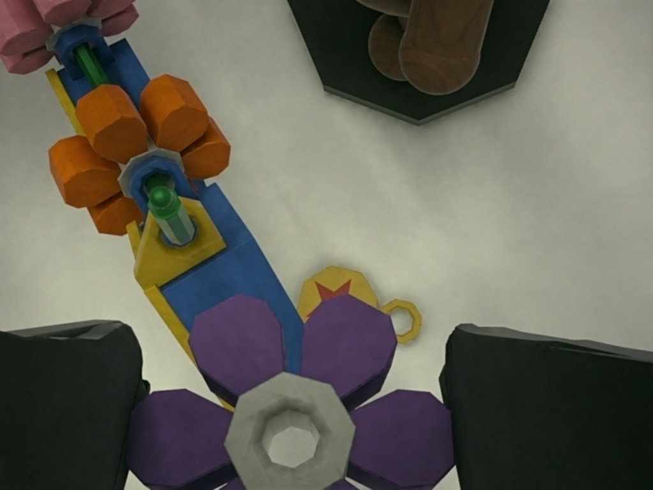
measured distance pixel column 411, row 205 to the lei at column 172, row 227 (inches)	10.0
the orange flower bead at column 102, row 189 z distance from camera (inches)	7.6
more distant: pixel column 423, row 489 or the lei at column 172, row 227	lei at column 172, row 227
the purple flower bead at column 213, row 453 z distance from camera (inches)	4.1
